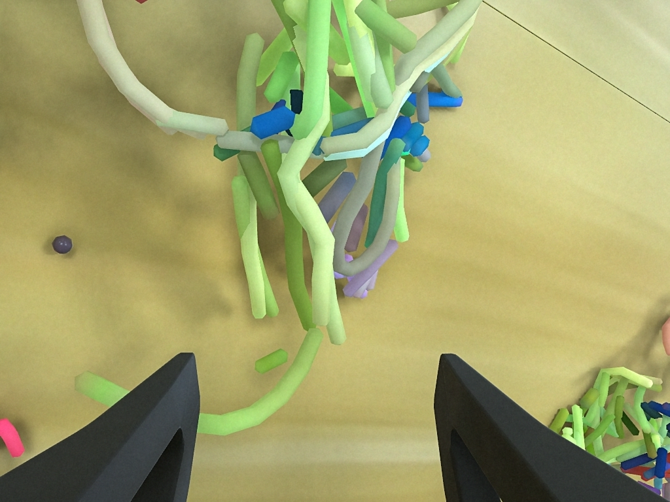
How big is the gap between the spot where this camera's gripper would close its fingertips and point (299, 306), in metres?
0.061

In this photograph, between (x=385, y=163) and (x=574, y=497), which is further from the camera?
(x=385, y=163)

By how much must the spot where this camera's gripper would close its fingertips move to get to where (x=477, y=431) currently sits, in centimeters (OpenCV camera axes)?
(2.6, 0.2, -2.8)

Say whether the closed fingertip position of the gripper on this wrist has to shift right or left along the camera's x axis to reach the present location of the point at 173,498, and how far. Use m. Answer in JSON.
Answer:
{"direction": "left", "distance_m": 0.024}

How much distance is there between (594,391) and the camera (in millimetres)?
355

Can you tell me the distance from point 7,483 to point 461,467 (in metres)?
0.072

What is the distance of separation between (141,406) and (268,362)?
0.103m

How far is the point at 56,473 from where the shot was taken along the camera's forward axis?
0.223ft

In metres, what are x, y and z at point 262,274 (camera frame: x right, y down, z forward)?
(-0.023, 0.007, 0.184)

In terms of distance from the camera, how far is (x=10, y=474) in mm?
68

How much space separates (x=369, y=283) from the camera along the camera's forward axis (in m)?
0.220

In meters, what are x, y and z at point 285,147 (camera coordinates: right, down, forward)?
(-0.012, -0.025, 0.139)

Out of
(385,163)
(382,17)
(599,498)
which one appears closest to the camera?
(599,498)

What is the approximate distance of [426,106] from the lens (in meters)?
0.198

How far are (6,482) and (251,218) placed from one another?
10.5 centimetres

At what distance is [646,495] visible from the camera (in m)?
0.065

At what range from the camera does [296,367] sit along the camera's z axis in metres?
0.162

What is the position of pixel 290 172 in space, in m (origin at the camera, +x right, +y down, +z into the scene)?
(-0.011, -0.019, 0.137)

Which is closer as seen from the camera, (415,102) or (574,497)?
(574,497)

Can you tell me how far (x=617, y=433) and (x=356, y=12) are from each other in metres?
0.333

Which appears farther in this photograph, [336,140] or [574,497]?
[336,140]

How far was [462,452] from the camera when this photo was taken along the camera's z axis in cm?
10.5

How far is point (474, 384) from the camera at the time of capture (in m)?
0.097

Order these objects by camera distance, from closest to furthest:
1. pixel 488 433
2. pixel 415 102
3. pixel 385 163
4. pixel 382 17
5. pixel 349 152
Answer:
pixel 488 433 → pixel 382 17 → pixel 349 152 → pixel 385 163 → pixel 415 102

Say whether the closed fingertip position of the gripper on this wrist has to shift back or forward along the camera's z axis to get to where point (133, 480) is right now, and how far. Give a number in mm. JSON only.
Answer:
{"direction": "back", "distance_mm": 38}

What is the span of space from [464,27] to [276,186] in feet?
0.204
